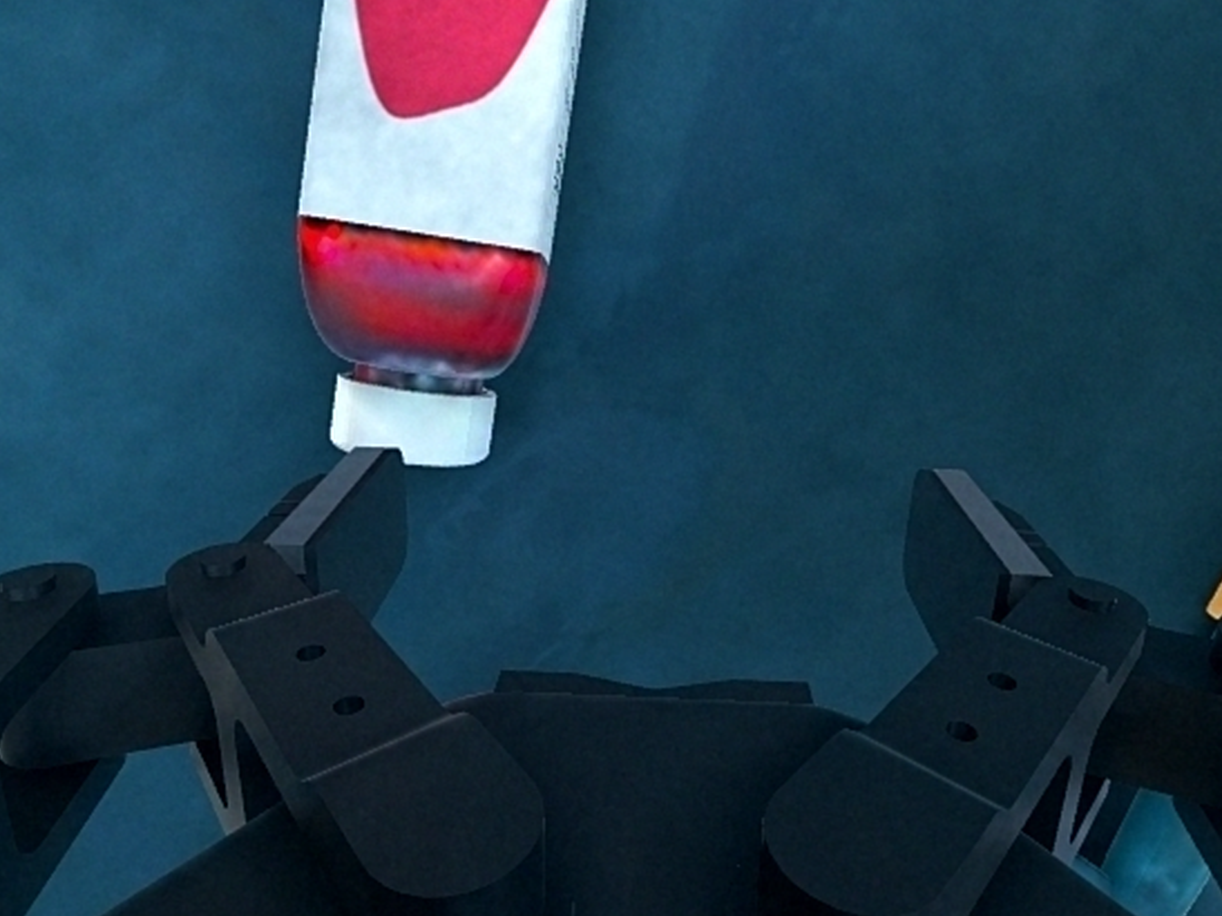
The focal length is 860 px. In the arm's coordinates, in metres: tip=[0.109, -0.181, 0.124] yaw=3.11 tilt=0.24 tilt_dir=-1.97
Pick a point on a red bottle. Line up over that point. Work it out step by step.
Red bottle: pixel (409, 108)
Spot straight below the gripper: (628, 426)
Error right in the image ≈ -0.052 m
Error up in the image ≈ 0.073 m
Image right, in the arm's axes = (cos(yaw), sin(yaw)) = (cos(3.11), sin(3.11)) = (-1.000, 0.032)
Image up, in the arm's axes = (-sin(yaw), cos(yaw)) = (-0.032, -1.000)
Move = error right · image right + error up · image up = -0.052 · (-1.000, 0.032) + 0.073 · (-0.032, -1.000) = (0.050, -0.075) m
Goal = tip + move = (0.109, -0.181) + (0.050, -0.075) = (0.159, -0.256) m
Length of the move = √(0.050² + (-0.075)²) = 0.090 m
Already lined up (within 0.02 m)? 0.090 ≥ 0.02, so no
